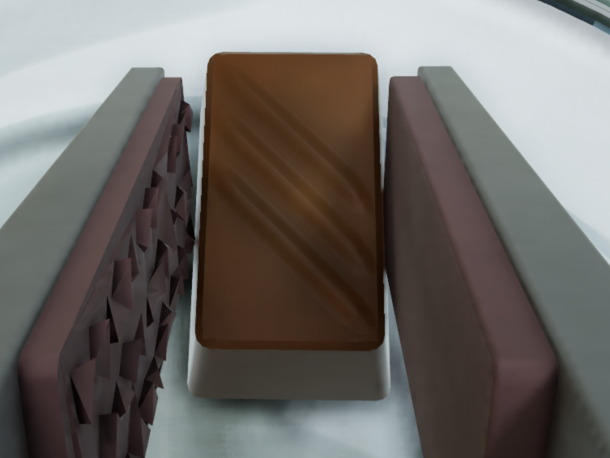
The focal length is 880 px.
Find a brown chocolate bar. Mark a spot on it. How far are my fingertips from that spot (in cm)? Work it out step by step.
Where the fingertips would meet: at (289, 163), depth ≈ 9.5 cm
Brown chocolate bar: at (280, 155), depth ≈ 9.0 cm
Forward = object depth - fingertip depth = 9.0 - 9.5 = -0.5 cm
Right of the fingertips ≈ -0.1 cm
Down from the fingertips ≈ 0.0 cm
Straight-line distance = √(forward² + right² + down²) = √((-0.5)² + (-0.1)² + 0.0²) = 0.5 cm
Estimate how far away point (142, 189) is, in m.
0.07
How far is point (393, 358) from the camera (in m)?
0.11
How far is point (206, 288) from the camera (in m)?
0.09
